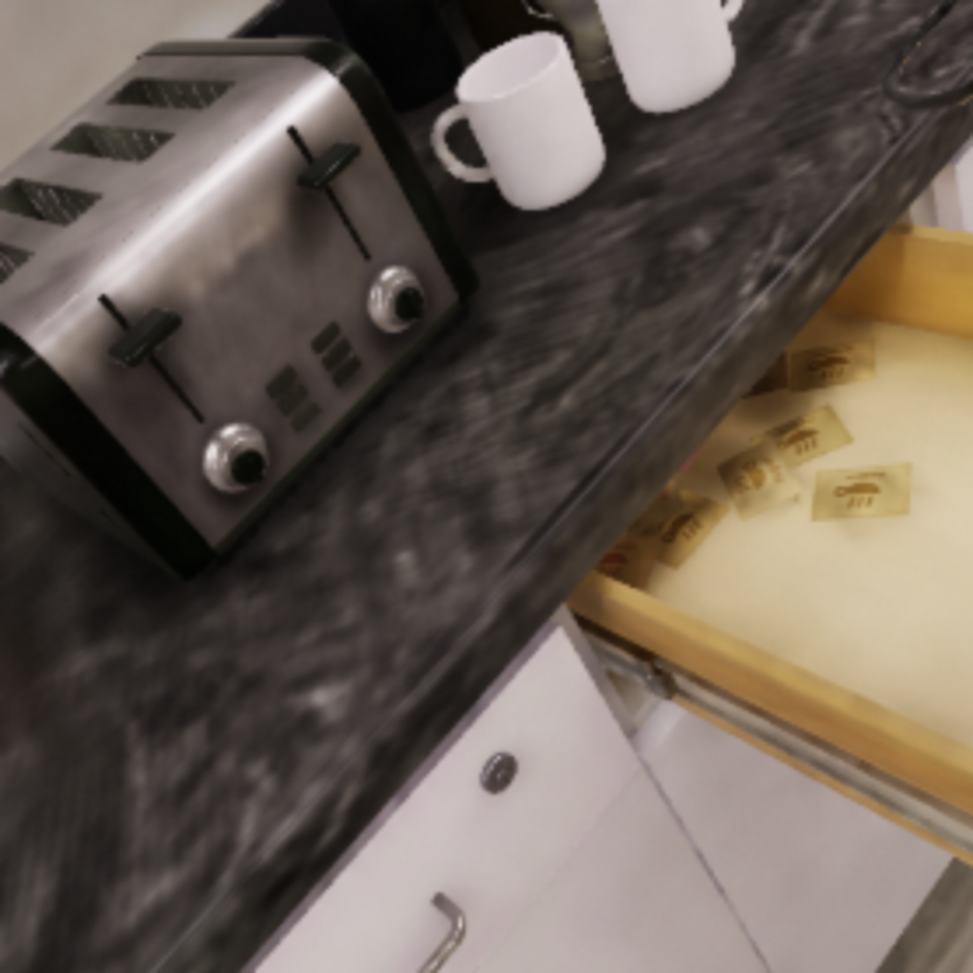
the white mug near (544, 113) breadth = 110 mm
